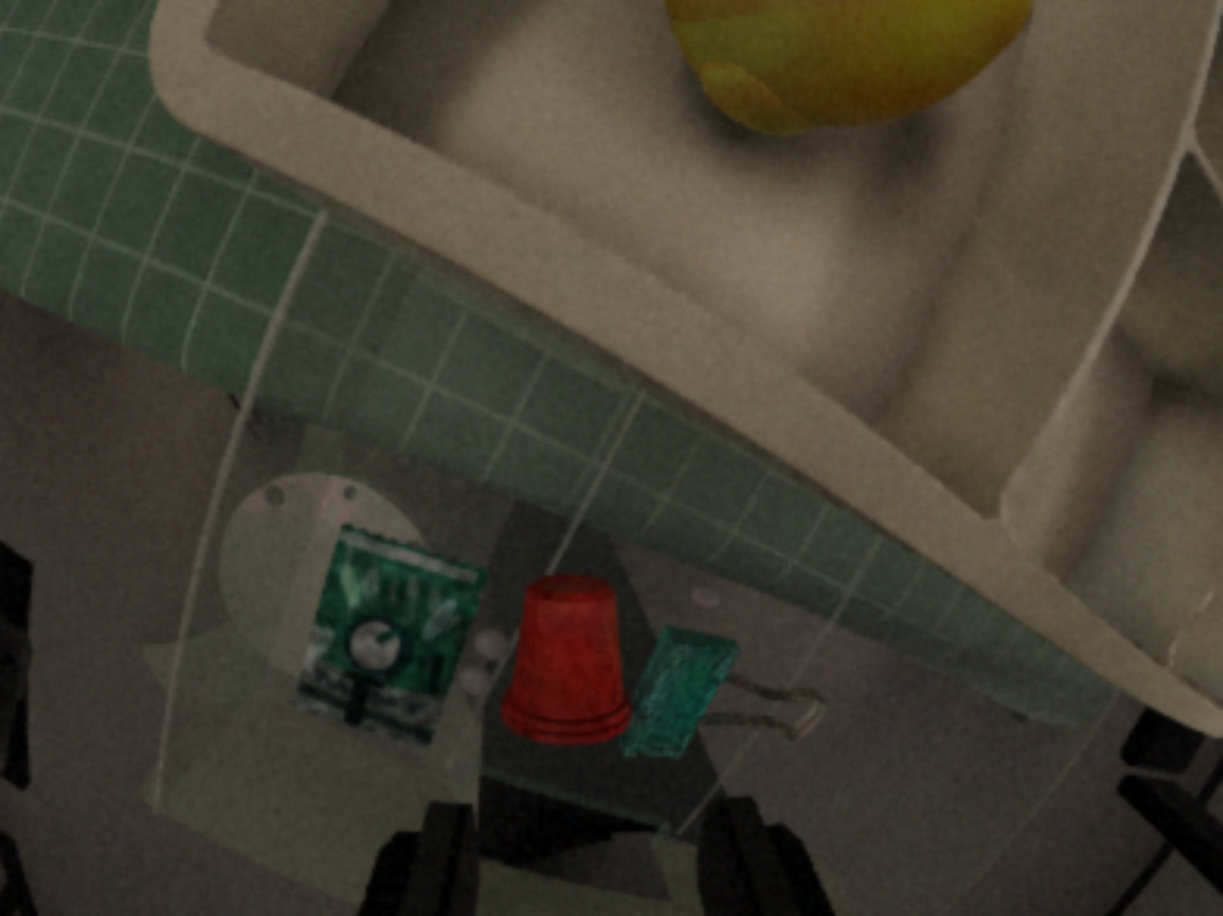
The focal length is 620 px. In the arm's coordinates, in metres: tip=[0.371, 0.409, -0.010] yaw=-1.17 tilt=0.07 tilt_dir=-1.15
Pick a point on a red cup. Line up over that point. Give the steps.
Red cup: at (598, 708)
Where the gripper would land: (573, 743)
Error right in the picture ≈ 0.005 m
Error up in the picture ≈ 0.005 m
Picture right, in the arm's axes = (cos(yaw), sin(yaw)) = (cos(-1.17), sin(-1.17)) = (0.390, -0.921)
Picture up, in the arm's axes = (-sin(yaw), cos(yaw)) = (0.921, 0.390)
Move = error right × picture right + error up × picture up = 0.005 × (0.390, -0.921) + 0.005 × (0.921, 0.390) = (0.007, -0.003) m
Goal = tip + move = (0.371, 0.409) + (0.007, -0.003) = (0.378, 0.406) m
Distance to move = √(0.007² + (-0.003)²) = 0.008 m
Lined up before moving (within 0.02 m)? 0.008 < 0.02, so yes
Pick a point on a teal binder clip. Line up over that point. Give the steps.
Teal binder clip: at (655, 701)
Where the gripper would land: (573, 743)
Error right in the picture ≈ 0.022 m
Error up in the picture ≈ -0.004 m
Picture right, in the arm's axes = (cos(yaw), sin(yaw)) = (cos(-1.17), sin(-1.17)) = (0.390, -0.921)
Picture up, in the arm's axes = (-sin(yaw), cos(yaw)) = (0.921, 0.390)
Move = error right × picture right + error up × picture up = 0.022 × (0.390, -0.921) + (-0.004) × (0.921, 0.390) = (0.005, -0.022) m
Goal = tip + move = (0.371, 0.409) + (0.005, -0.022) = (0.376, 0.387) m
Distance to move = √(0.005² + (-0.022)²) = 0.023 m
Lined up before moving (within 0.02 m)? 0.023 ≥ 0.02, so no
